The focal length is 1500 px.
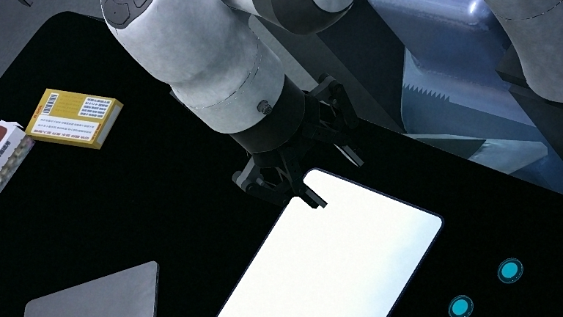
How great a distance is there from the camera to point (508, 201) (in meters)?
1.660

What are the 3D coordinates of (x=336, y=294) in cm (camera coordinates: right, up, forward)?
(6.3, -15.6, 171.7)

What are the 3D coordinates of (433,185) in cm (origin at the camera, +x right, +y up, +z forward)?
(17.5, -3.1, 172.8)

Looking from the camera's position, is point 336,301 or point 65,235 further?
point 65,235

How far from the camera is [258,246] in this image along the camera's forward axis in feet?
5.985

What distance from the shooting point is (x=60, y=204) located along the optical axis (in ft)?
6.760

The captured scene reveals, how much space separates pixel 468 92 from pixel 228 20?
77.9 cm

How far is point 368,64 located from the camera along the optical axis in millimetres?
2106

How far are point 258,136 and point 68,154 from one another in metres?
0.814

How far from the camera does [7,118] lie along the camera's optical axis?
2.224 metres

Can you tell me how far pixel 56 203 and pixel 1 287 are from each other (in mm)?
136

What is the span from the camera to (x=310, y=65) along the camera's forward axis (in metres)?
2.186

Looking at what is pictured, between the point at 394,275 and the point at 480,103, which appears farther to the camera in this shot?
the point at 480,103

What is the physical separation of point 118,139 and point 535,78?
64.7cm

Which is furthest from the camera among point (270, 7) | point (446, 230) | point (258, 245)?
point (258, 245)

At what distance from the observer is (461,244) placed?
5.459 feet

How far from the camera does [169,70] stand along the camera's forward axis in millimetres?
1252
